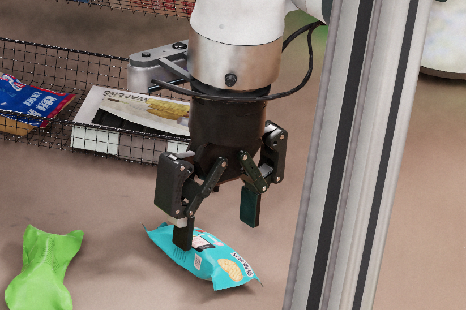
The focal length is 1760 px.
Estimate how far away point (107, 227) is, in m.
1.812
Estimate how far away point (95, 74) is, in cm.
212.5
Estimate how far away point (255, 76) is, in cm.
161.9
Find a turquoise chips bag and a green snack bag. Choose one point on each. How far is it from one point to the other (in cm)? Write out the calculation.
Turquoise chips bag: pixel (229, 271), depth ≈ 170.4 cm
Green snack bag: pixel (52, 295), depth ≈ 165.7 cm
Difference in the image plane ≈ 16.9 cm
Depth difference = 170.4 − 165.7 = 4.7 cm
Distance = √(difference in the image plane² + depth difference²) = √(16.9² + 4.7²) = 17.5 cm
